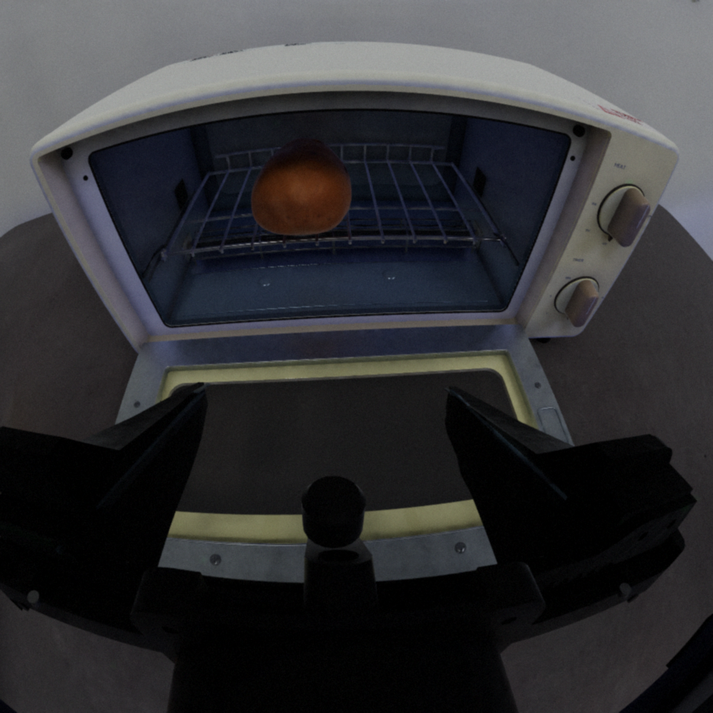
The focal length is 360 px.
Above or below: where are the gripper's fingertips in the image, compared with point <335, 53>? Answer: below
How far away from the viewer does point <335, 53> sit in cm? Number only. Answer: 16.4
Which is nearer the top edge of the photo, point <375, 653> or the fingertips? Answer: the fingertips
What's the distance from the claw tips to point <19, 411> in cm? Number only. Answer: 33.7
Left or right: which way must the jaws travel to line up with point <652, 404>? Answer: right
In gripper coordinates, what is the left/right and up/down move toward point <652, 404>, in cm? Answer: right 29.7 and down 7.8
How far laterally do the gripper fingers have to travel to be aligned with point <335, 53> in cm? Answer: right 0.7
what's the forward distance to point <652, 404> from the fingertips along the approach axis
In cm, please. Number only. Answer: 7.4
